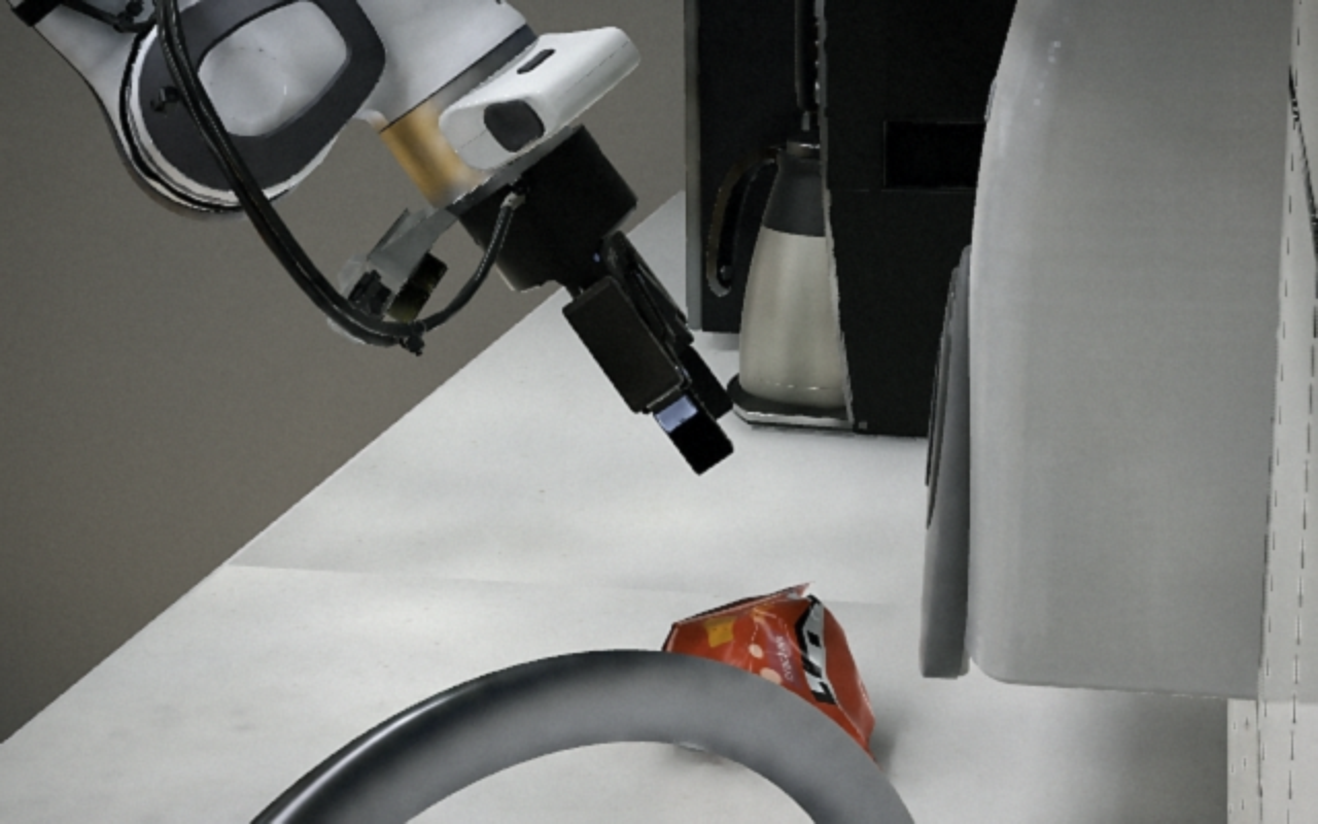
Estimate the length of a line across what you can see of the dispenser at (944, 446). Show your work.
Real size ≈ 12.3 cm
Edge pixels: (944, 679), (945, 306)
Apparent size = √((945 - 944)² + (679 - 306)²) = 373 px
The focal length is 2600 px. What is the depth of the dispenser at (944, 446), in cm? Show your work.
Distance from the camera = focal length × real size / apparent size = 2600 × 12.3 / 373 = 85.7 cm
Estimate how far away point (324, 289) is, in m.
1.030
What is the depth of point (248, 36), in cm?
114.7
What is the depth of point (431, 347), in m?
3.135
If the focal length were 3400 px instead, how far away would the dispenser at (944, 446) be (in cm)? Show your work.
Distance from the camera = focal length × real size / apparent size = 3400 × 12.3 / 373 = 112.1 cm
